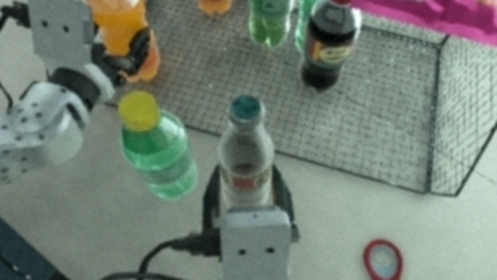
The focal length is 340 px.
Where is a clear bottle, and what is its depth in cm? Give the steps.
Position in the image: (250, 154)
Edge pixels: (219, 164), (271, 164)
Size in pixels = 271 - 219 = 52 px
Actual size ≈ 4.7 cm
Distance from the camera = focal length * actual size / size in pixels = 340 * 4.7 / 52 = 30.7 cm
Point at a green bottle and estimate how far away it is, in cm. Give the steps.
Position in the image: (170, 175)
Edge pixels: (132, 167), (189, 144)
Size in pixels = sqrt((189 - 132)^2 + (167 - 144)^2) = 61 px
Actual size ≈ 5.8 cm
Distance from the camera = focal length * actual size / size in pixels = 340 * 5.8 / 61 = 32.3 cm
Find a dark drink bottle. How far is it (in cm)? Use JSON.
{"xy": [326, 31], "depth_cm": 38.5}
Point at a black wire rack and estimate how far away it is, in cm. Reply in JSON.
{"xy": [429, 188], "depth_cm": 44.2}
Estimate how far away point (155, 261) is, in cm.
38.6
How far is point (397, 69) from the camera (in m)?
0.54
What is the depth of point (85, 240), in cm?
39.2
